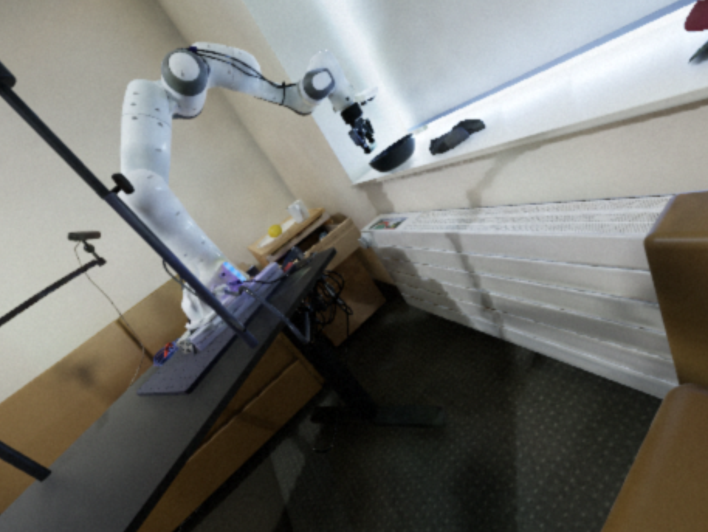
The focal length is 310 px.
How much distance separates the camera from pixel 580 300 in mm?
683

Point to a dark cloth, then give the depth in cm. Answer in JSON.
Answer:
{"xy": [465, 129], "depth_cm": 91.7}

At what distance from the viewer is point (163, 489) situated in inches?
17.51

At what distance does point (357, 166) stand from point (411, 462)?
3.885ft

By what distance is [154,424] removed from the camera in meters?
0.62

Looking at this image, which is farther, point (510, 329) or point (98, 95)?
point (98, 95)

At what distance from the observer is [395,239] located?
3.833 ft

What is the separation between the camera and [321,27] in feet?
4.21

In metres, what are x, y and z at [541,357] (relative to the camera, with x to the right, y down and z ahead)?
(0.655, 0.323, 1.105)

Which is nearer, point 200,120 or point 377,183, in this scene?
point 377,183

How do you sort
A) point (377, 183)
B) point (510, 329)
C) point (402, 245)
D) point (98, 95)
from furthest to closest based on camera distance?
1. point (98, 95)
2. point (377, 183)
3. point (402, 245)
4. point (510, 329)

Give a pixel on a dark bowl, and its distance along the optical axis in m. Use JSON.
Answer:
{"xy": [384, 158], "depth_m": 1.078}

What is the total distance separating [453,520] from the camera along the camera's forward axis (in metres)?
0.86

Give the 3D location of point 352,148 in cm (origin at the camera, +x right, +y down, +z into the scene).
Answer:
(-0.9, -51.7, 139.9)

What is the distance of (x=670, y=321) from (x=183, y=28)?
238.7 cm

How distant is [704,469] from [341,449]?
1.11m

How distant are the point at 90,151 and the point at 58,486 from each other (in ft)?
5.80

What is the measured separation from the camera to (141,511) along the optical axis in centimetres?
42.0

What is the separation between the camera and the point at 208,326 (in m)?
0.79
